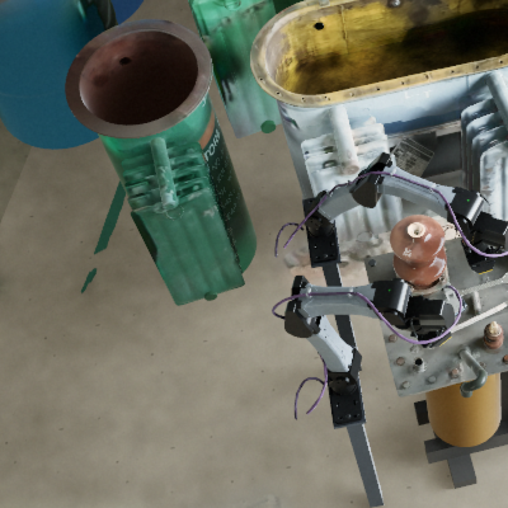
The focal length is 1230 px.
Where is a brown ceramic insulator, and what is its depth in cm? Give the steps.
Position in the image: (417, 268)
Edges: (414, 214), (422, 286)
Size in the image = sqrt((422 - 414)^2 + (286 - 214)^2) = 72 px
Real size: about 18.3 cm
Distance from the camera = focal length * real size / size in the image = 1230 * 18.3 / 72 = 312.6 cm
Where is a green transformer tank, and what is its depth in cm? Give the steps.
Position in the image: (125, 88)
Edges: (113, 26), (242, 285)
Size in the image = sqrt((242 - 113)^2 + (285 - 26)^2) = 289 px
Real size: about 88.1 cm
Distance from the camera = focal length * real size / size in the image = 1230 * 88.1 / 289 = 375.0 cm
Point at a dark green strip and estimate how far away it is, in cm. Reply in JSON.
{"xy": [108, 229], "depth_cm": 437.7}
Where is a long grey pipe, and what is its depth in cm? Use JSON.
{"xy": [478, 370], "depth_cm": 275.1}
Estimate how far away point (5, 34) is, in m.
4.030
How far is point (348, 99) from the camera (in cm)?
339.9
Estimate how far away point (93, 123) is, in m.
3.421
